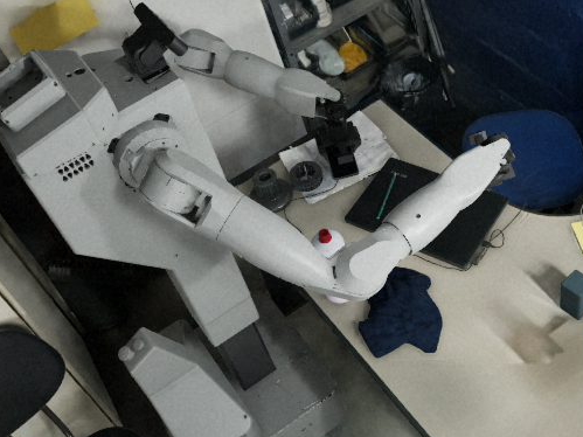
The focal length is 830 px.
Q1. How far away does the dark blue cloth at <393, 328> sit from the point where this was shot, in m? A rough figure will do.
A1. 2.1 m

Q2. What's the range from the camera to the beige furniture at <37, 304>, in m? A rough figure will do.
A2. 2.6 m

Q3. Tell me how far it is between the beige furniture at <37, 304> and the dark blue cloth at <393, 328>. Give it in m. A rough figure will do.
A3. 1.2 m

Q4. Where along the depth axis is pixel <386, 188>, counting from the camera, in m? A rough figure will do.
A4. 2.4 m

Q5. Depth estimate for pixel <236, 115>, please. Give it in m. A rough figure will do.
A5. 3.1 m

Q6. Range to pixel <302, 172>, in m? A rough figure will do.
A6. 2.5 m

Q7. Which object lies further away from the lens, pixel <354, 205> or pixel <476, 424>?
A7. pixel <354, 205>

